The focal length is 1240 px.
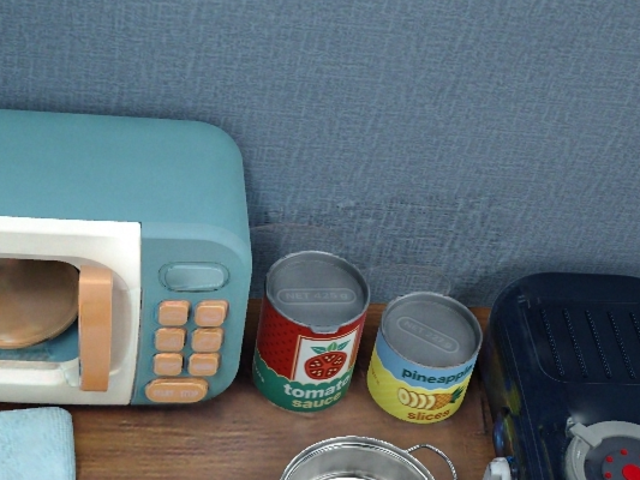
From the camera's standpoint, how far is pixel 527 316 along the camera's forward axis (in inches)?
32.90

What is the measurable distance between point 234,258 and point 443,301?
0.578 ft

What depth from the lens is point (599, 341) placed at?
82.6 cm

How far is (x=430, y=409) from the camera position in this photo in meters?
0.800

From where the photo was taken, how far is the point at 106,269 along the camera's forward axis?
2.292 feet

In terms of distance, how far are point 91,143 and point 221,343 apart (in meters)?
0.143

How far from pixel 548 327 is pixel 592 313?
0.126 ft

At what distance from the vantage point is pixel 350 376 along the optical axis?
2.645ft

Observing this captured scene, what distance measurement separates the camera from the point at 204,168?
2.400 feet

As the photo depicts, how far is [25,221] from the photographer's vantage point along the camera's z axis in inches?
26.74

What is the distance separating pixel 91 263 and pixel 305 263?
15.4cm

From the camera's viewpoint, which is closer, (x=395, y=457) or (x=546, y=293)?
(x=395, y=457)

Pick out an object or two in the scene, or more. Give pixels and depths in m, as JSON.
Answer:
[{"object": "yellow pineapple can", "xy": [400, 389], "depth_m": 0.792}, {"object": "red tomato sauce can", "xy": [315, 376], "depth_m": 0.777}]

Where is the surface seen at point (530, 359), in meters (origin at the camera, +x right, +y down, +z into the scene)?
(0.136, 0.077, 0.802)

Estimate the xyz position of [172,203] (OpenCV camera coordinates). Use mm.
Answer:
(-84, -21, 705)

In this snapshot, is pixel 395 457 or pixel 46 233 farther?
pixel 395 457

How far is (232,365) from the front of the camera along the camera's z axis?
768 millimetres

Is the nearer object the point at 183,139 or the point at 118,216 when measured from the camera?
the point at 118,216
